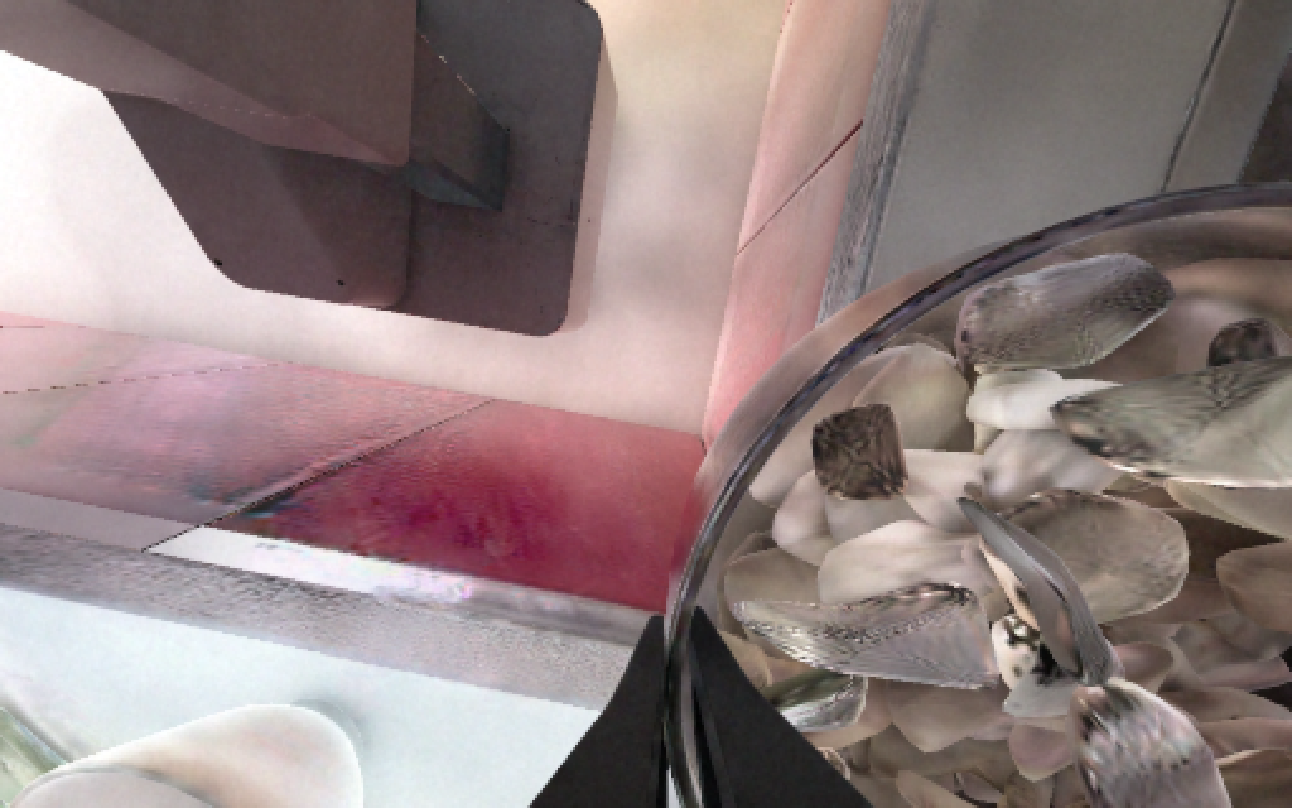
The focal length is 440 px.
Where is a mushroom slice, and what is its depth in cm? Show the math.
Position in the image: (1212, 405)
Edge pixels: (1168, 376), (1186, 481)
Size in the image = √((1186 - 1168)² + (481 - 376)²) = 107 px
Actual size ≈ 1.3 cm
Distance = focal length · actual size / size in the image = 440 · 1.3 / 107 = 5.3 cm
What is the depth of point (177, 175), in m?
0.536
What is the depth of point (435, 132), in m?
0.492
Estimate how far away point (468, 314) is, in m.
0.734
